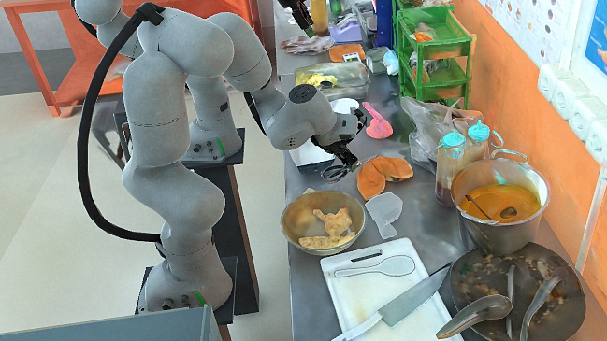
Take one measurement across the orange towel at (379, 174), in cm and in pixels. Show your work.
True size: about 17.9 cm
Endpoints: (358, 186), (405, 160)
Apparent size = sqrt((405 - 358)^2 + (186 - 160)^2) = 54 px
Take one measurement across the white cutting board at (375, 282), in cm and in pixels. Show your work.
True size: about 25.3 cm
Endpoints: (330, 297), (424, 267)
Apparent size = sqrt((424 - 330)^2 + (297 - 267)^2) = 99 px
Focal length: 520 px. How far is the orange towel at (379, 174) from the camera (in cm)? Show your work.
Depth = focal length * true size / apparent size = 520 * 17.9 / 54 = 172.4 cm
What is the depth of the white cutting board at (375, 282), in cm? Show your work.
Depth = focal length * true size / apparent size = 520 * 25.3 / 99 = 132.9 cm
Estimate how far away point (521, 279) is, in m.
1.25
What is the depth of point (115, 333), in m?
0.59
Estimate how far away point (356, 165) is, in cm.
153.2
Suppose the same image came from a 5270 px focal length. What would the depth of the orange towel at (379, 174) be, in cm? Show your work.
Depth = focal length * true size / apparent size = 5270 * 17.9 / 54 = 1746.9 cm
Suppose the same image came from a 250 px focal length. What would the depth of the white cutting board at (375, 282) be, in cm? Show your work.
Depth = focal length * true size / apparent size = 250 * 25.3 / 99 = 63.9 cm
